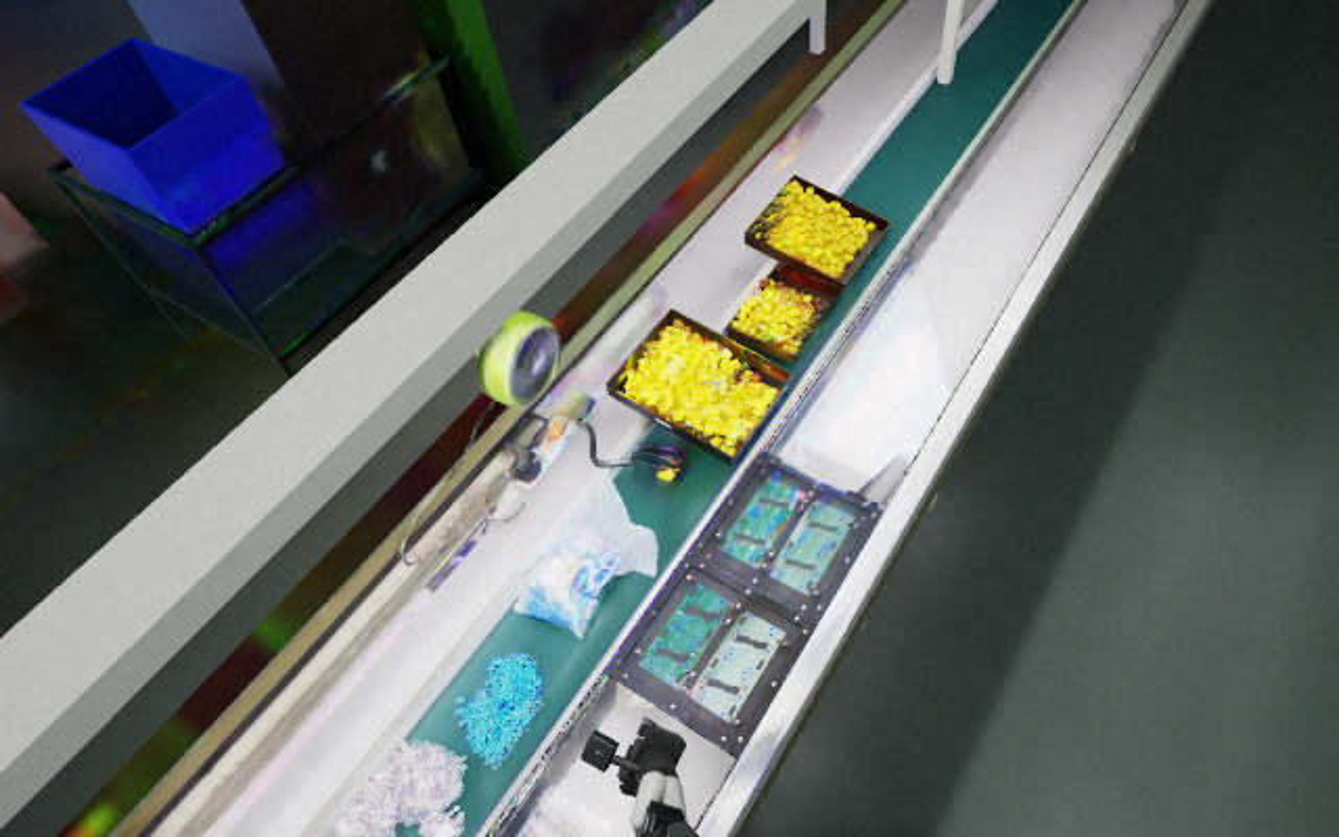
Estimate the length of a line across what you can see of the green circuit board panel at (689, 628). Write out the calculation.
Real span ≈ 17.7 cm
Edge pixels: (657, 677), (714, 592)
Apparent span = √((714 - 657)² + (677 - 592)²) = 102 px
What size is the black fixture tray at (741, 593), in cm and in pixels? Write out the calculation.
Real span ≈ 26.1 cm
Edge pixels: (646, 612), (778, 691)
Apparent span = √((778 - 646)² + (691 - 612)²) = 154 px
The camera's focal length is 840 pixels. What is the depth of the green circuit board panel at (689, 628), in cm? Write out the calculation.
Distance from the camera = focal length · real span / apparent span = 840 · 17.7 / 102 = 145.8 cm
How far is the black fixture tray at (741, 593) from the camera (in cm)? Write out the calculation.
Distance from the camera = focal length · real span / apparent span = 840 · 26.1 / 154 = 142.4 cm
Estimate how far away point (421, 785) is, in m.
1.319
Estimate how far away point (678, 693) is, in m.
1.381
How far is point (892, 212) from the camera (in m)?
2.008
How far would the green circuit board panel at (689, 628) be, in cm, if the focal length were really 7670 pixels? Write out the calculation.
Distance from the camera = focal length · real span / apparent span = 7670 · 17.7 / 102 = 1331.0 cm
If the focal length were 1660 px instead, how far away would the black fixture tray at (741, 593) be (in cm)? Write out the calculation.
Distance from the camera = focal length · real span / apparent span = 1660 · 26.1 / 154 = 281.3 cm
